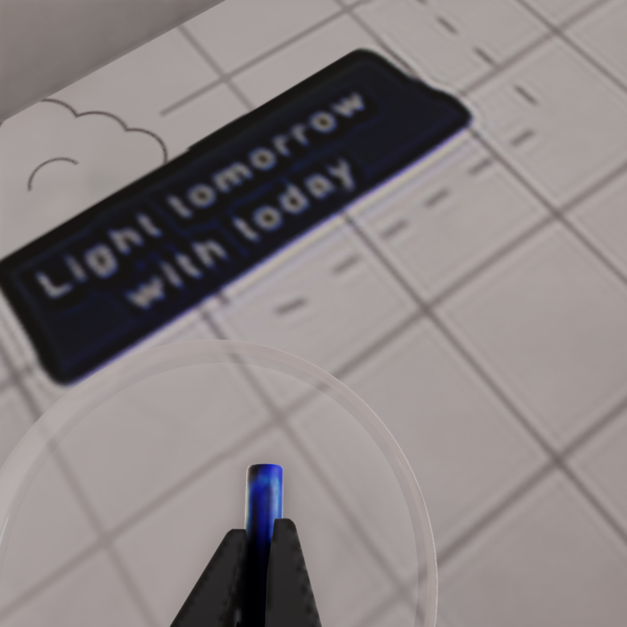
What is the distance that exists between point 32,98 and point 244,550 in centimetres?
15.2

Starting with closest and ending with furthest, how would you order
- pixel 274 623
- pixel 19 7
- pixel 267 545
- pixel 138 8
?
pixel 274 623, pixel 267 545, pixel 19 7, pixel 138 8

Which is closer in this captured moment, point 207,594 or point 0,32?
point 207,594

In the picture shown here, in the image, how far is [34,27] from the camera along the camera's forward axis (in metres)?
0.16

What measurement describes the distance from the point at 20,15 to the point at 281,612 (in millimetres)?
163

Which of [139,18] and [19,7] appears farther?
[139,18]

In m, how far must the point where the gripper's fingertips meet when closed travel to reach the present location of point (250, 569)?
0.005

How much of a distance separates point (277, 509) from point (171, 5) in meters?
0.16

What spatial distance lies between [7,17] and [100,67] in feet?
0.11

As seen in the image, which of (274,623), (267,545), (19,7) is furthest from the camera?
(19,7)

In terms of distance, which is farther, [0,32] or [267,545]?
[0,32]

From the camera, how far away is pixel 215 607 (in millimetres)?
82

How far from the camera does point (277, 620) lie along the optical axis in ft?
0.25

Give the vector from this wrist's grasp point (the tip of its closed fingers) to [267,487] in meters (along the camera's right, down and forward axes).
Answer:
(0.001, -0.010, 0.003)

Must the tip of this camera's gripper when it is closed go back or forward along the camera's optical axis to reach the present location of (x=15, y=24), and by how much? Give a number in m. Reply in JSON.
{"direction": "forward", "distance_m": 0.048}

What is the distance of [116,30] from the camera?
0.18m

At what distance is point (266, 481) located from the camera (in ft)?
0.37

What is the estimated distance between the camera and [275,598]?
0.262 ft

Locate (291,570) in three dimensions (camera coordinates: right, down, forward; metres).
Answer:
(-0.003, 0.039, 0.087)

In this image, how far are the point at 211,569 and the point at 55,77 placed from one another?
0.15 meters

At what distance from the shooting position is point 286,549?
9.2 centimetres

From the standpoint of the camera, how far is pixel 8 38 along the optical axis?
0.518 ft

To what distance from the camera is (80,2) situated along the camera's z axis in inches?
6.40

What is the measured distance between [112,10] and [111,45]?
0.01 meters

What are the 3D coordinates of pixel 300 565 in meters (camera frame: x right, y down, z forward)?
(-0.002, 0.039, 0.088)

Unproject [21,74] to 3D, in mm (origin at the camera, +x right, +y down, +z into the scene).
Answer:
(-86, -71, 168)
